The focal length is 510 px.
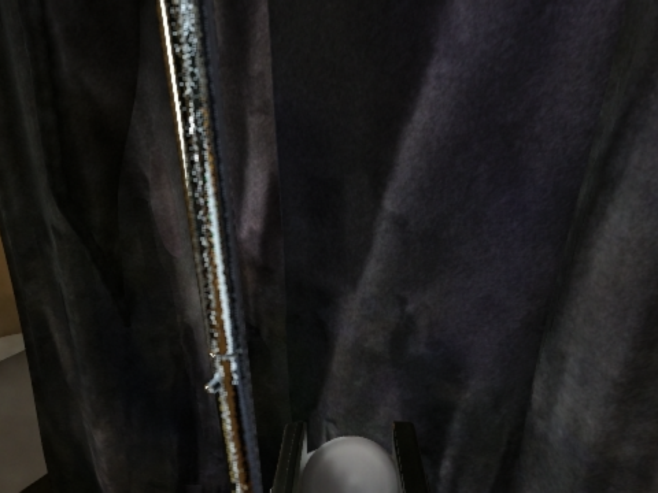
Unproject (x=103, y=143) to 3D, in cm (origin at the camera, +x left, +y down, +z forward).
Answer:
(15.3, -7.0, 35.0)

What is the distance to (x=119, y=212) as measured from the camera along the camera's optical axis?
397 millimetres

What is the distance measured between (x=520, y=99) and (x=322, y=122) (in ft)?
0.27

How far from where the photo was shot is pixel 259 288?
1.249 ft

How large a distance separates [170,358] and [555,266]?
0.38 meters

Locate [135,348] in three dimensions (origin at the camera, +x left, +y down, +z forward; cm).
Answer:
(18.0, 9.5, 47.8)

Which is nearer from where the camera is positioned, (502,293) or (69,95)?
(502,293)

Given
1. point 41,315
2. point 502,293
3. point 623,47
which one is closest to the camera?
point 623,47

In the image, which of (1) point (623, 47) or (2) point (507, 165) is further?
(2) point (507, 165)

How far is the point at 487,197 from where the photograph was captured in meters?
0.20

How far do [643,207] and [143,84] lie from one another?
0.30 meters

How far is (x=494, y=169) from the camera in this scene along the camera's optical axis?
19.4 cm

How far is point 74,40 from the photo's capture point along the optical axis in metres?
0.29

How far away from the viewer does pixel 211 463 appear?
22.55 inches

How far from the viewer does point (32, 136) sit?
0.38m

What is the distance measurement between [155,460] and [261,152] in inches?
16.40

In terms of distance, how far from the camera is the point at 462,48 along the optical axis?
180 millimetres
